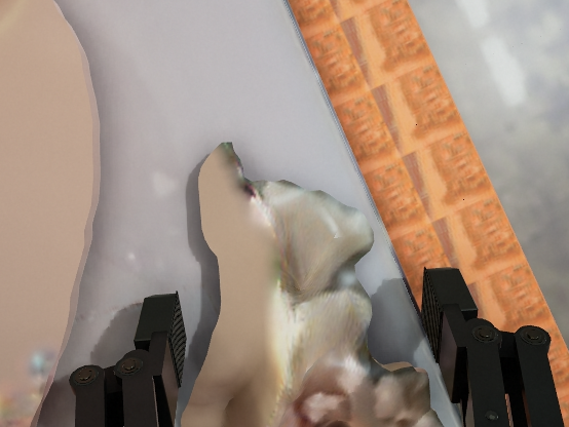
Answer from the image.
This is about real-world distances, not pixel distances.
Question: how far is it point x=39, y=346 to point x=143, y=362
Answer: 0.036 m

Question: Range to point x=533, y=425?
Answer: 0.130 m

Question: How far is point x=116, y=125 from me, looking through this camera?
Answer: 0.185 m

